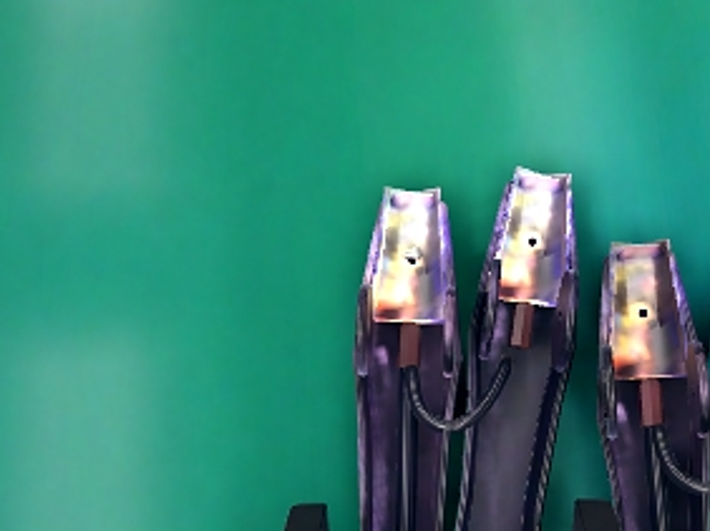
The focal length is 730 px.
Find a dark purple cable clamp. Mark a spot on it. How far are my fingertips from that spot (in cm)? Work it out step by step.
Where the fingertips would meet: at (451, 527), depth ≈ 17.8 cm
Dark purple cable clamp: at (512, 356), depth ≈ 21.4 cm
Ahead = object depth - fingertip depth = 21.4 - 17.8 = 3.6 cm
Right of the fingertips ≈ 1.8 cm
Down from the fingertips ≈ -3.7 cm
Total distance = √(ahead² + right² + down²) = √(3.6² + 1.8² + (-3.7)²) = 5.5 cm
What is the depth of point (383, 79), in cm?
23.8
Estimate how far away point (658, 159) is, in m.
0.23
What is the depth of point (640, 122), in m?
0.23
